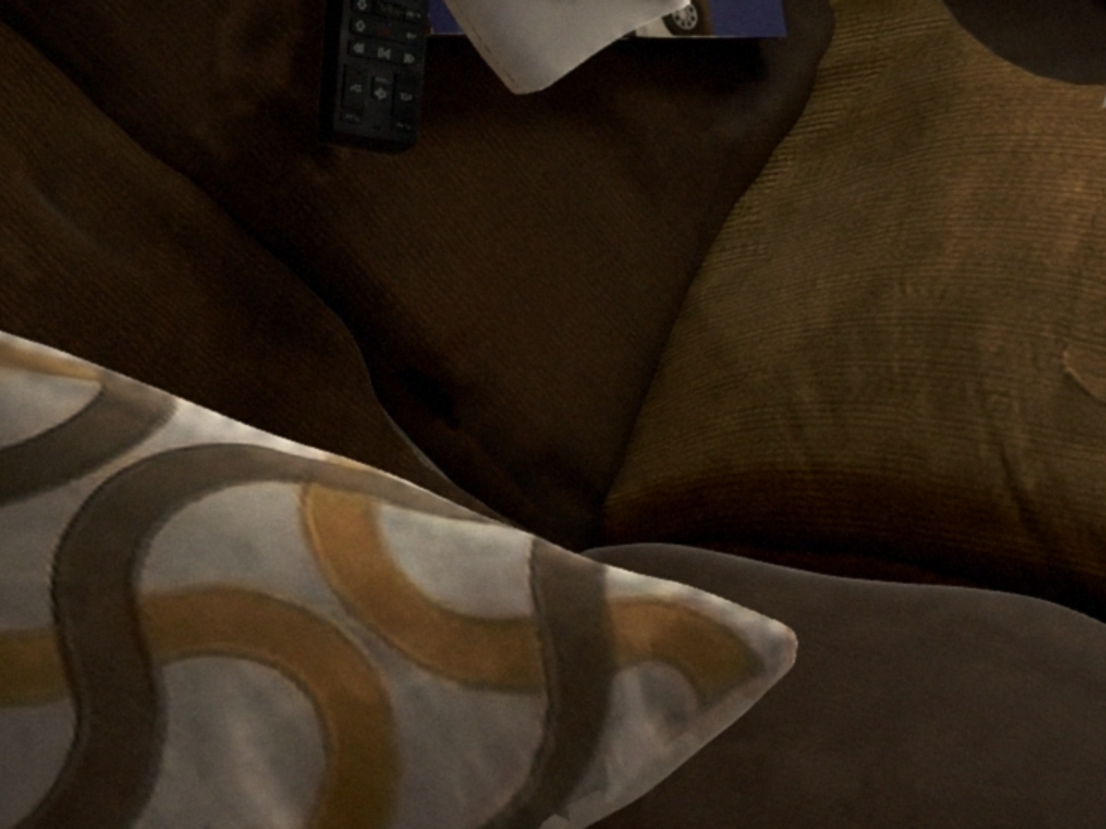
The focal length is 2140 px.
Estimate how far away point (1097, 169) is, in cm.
92.2
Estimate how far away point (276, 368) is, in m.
0.930
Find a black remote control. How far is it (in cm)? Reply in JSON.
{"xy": [362, 23], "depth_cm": 88.5}
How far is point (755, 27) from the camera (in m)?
1.083
